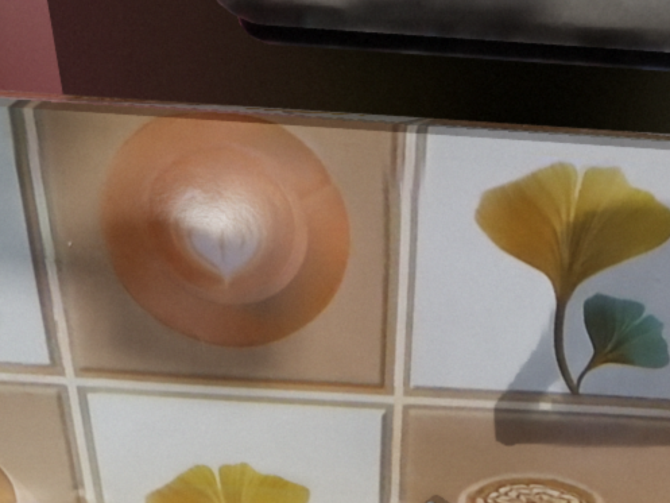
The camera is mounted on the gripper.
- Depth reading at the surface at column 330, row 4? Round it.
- about 35 cm
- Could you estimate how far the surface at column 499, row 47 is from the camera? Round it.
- about 39 cm
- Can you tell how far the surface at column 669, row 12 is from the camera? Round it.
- about 27 cm
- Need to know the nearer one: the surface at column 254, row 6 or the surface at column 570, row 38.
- the surface at column 570, row 38
